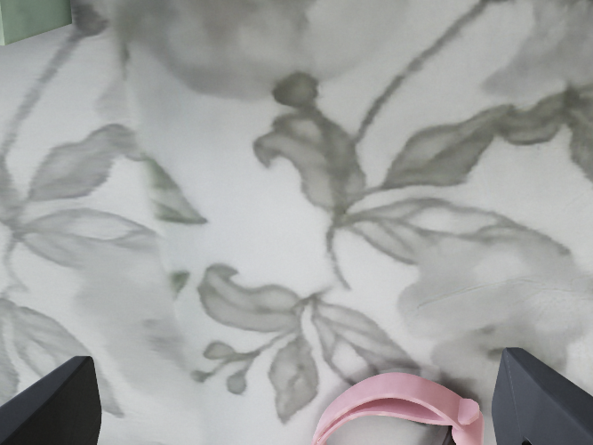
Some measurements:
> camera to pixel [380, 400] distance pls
about 22cm
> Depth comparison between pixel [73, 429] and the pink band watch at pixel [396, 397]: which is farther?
the pink band watch at pixel [396, 397]
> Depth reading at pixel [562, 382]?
about 9cm
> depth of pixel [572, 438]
about 8cm
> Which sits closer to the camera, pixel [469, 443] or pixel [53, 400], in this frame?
pixel [53, 400]
